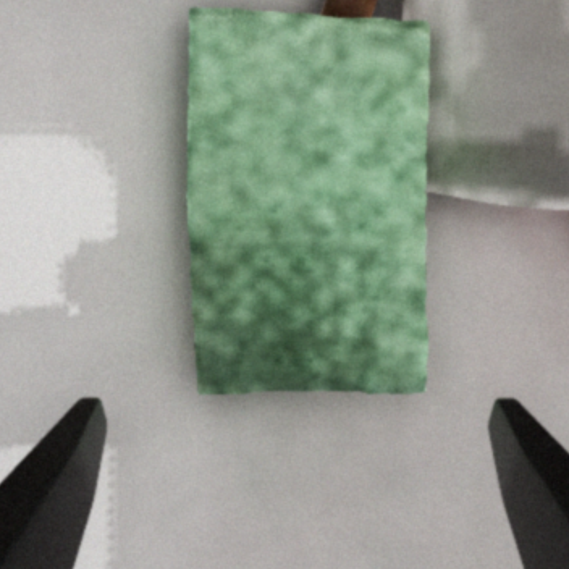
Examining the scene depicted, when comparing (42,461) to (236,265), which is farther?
(236,265)

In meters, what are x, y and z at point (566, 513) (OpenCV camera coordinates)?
(0.047, 0.038, 0.101)

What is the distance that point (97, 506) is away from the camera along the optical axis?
18.9cm

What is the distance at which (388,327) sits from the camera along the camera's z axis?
167mm

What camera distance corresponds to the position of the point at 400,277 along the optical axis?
16.6 cm

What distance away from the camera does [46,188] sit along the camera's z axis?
0.559 ft

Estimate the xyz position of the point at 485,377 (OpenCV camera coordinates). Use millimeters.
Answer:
(75, 34, 219)

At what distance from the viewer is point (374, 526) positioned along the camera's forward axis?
216mm

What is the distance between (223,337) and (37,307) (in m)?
0.057

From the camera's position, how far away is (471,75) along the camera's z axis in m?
0.169

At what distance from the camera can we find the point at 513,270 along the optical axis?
0.705 ft

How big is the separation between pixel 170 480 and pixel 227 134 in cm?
11.2

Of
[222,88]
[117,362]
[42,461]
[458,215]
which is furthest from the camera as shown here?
[458,215]

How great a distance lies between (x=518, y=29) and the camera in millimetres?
160

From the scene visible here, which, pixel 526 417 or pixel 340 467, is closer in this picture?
pixel 526 417

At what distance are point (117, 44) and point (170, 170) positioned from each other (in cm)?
4.0

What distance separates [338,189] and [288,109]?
2.7 cm
